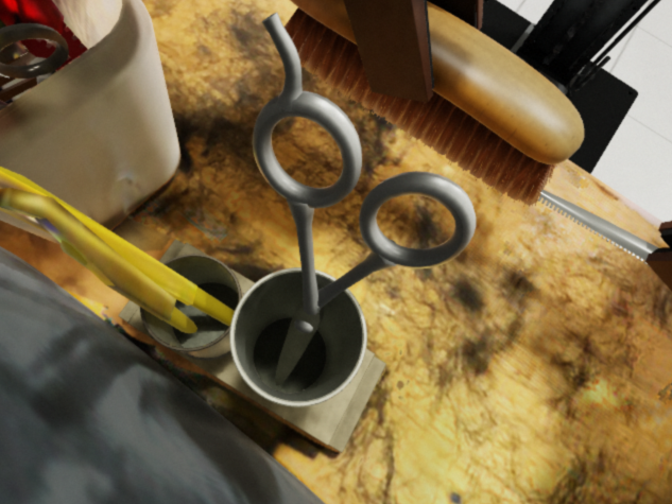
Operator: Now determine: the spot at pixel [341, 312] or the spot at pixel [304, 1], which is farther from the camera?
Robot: the spot at pixel [304, 1]
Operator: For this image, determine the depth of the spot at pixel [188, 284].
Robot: roughly 0.164 m
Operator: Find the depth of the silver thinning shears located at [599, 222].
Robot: roughly 0.192 m
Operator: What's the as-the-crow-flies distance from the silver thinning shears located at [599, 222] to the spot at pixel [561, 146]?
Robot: roughly 0.049 m
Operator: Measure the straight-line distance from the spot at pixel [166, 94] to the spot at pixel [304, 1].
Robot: roughly 0.073 m
